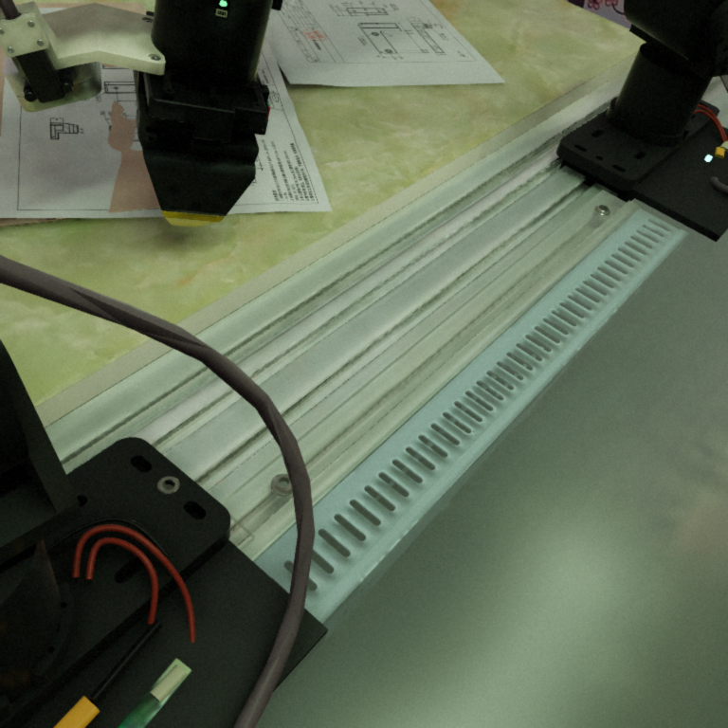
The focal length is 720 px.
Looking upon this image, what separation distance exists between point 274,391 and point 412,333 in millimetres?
96

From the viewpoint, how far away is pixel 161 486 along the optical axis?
1.029 ft

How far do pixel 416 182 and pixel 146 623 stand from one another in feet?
1.212

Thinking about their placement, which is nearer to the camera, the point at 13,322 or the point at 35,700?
the point at 35,700

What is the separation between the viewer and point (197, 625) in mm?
285

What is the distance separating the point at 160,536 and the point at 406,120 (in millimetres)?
421

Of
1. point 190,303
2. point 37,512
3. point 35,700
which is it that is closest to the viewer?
point 37,512

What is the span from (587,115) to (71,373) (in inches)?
21.72

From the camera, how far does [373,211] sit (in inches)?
20.05

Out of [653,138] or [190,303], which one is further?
[653,138]

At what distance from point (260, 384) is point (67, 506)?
0.563 ft

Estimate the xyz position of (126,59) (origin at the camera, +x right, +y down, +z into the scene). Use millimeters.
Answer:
(-117, -150, 352)

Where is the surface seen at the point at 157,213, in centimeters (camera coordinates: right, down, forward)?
(-13.2, -9.6, 46.0)

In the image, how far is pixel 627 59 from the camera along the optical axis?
0.767m

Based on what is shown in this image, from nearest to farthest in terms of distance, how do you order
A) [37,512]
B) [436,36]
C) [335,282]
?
[37,512] < [335,282] < [436,36]

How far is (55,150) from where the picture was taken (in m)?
0.484

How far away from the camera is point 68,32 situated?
36.1 cm

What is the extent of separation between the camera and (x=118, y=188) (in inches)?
18.50

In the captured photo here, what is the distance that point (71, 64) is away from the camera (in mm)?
350

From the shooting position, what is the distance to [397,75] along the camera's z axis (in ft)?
2.117

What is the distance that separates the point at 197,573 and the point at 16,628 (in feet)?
0.278

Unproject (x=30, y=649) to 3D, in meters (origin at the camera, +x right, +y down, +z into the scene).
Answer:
(-0.111, 0.095, 0.238)

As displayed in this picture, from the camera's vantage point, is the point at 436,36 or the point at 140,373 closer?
the point at 140,373
